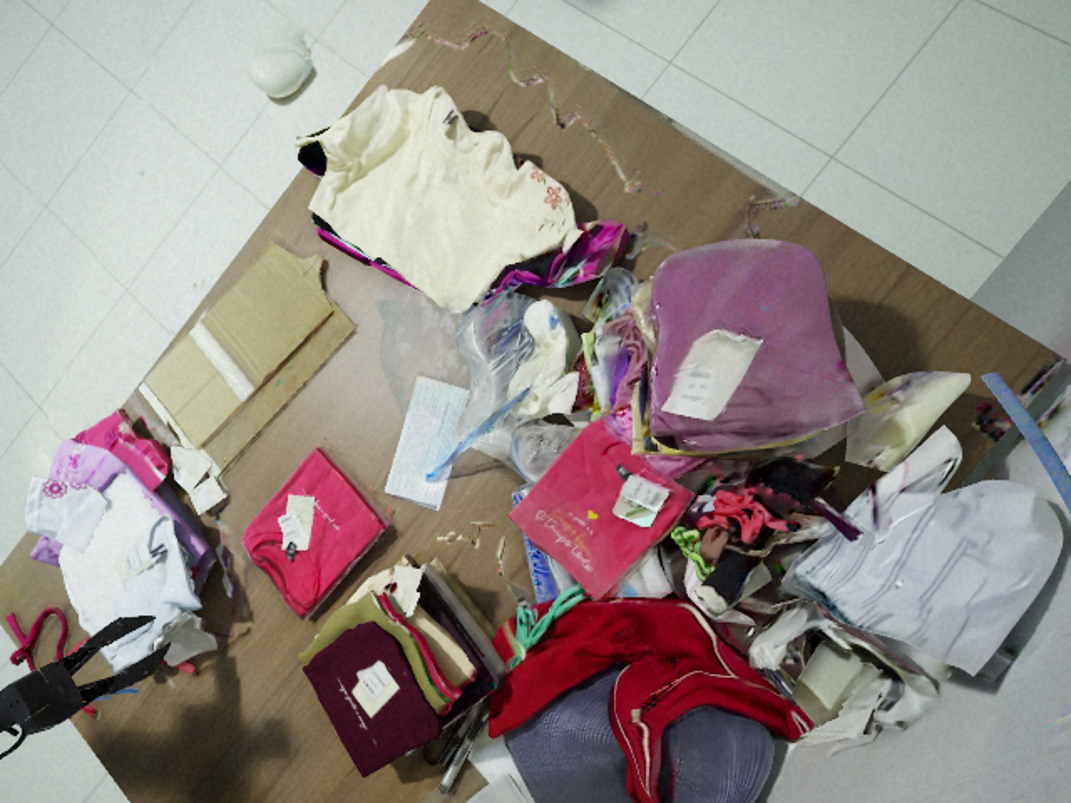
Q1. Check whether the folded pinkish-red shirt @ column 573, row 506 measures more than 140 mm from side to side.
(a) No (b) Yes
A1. (b) Yes

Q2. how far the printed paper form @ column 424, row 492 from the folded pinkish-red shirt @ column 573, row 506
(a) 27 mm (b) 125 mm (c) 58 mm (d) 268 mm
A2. (d) 268 mm

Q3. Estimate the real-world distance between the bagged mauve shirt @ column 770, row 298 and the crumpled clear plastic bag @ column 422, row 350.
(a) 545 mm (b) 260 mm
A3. (a) 545 mm

